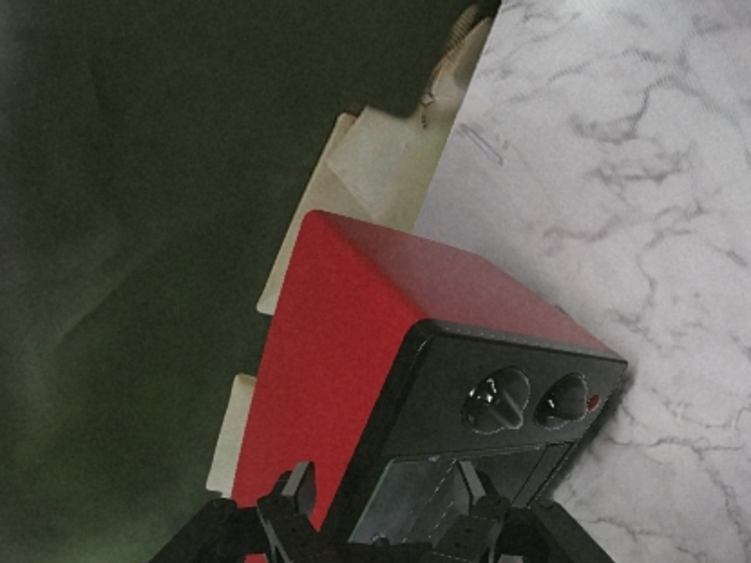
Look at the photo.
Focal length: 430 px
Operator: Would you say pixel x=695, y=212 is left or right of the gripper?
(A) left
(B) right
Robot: (B) right
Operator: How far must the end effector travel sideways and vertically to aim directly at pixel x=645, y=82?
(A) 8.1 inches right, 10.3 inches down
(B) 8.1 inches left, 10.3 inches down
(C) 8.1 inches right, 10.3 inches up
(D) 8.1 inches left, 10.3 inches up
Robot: (C) 8.1 inches right, 10.3 inches up
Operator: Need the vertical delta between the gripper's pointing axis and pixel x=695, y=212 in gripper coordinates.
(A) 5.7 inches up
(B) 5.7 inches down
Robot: (A) 5.7 inches up
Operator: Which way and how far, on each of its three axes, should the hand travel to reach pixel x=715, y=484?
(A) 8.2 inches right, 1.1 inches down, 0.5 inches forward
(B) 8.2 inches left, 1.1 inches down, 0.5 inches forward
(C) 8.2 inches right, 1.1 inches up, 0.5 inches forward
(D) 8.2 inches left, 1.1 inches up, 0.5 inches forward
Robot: (A) 8.2 inches right, 1.1 inches down, 0.5 inches forward
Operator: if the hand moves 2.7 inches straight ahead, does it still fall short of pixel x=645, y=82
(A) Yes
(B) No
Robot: (A) Yes
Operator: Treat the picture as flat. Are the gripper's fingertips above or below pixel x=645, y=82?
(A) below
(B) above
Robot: (A) below
